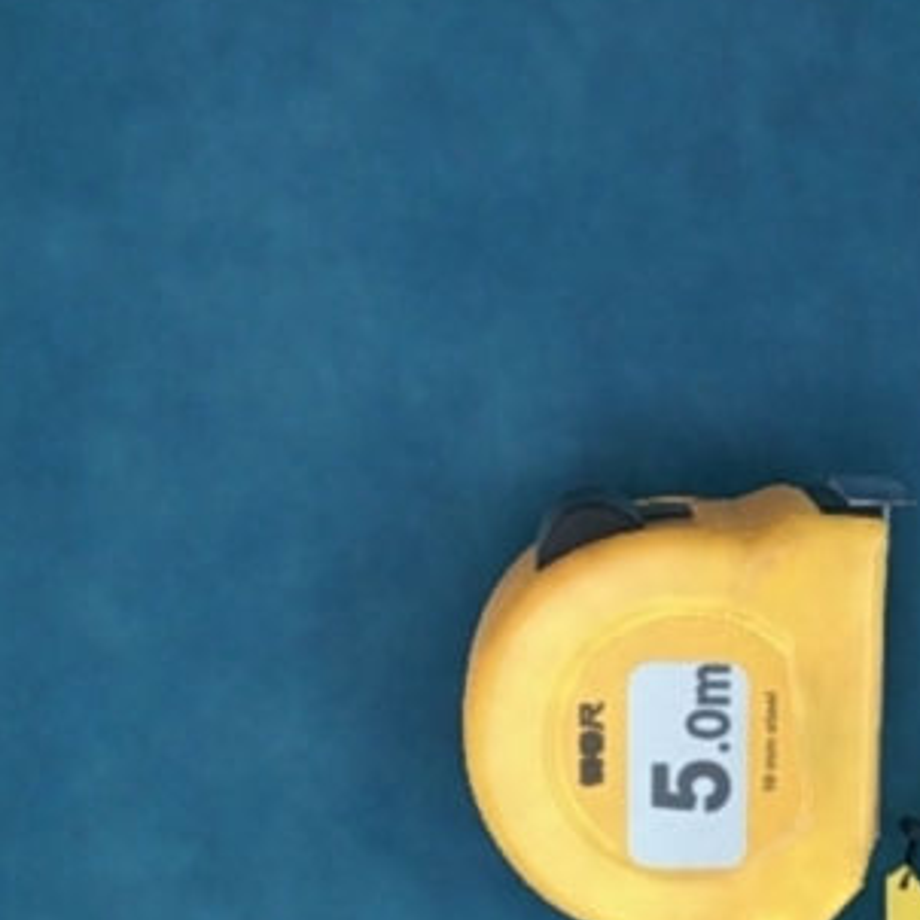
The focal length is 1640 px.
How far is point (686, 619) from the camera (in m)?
0.233
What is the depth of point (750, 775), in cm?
23.5
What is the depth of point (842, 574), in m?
0.231
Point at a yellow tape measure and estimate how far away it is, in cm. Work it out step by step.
Pixel: (653, 671)
Edges: (466, 675), (879, 720)
Span in pixels = √((879 − 466)² + (720 − 675)²) = 415 px
Actual span ≈ 5.9 cm
Distance from the camera = focal length × actual span / span in pixels = 1640 × 5.9 / 415 = 23.3 cm
